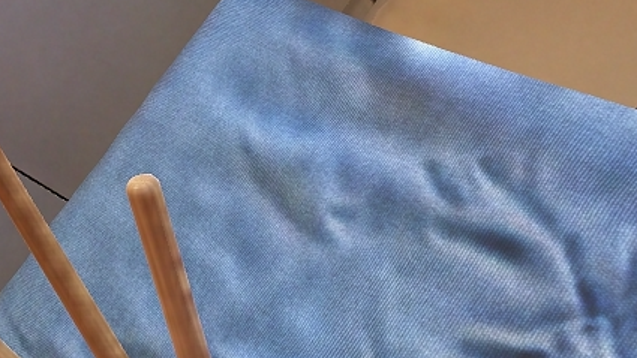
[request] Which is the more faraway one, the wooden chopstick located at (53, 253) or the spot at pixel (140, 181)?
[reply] wooden chopstick located at (53, 253)
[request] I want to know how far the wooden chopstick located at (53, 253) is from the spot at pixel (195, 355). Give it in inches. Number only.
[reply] 1.9
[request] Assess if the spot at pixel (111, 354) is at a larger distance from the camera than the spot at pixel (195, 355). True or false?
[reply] true
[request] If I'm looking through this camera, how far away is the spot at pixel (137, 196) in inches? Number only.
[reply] 5.4
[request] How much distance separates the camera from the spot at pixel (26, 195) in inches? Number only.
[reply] 7.2
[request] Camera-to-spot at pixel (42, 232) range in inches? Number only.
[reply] 7.3
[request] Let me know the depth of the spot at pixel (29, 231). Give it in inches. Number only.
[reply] 7.2
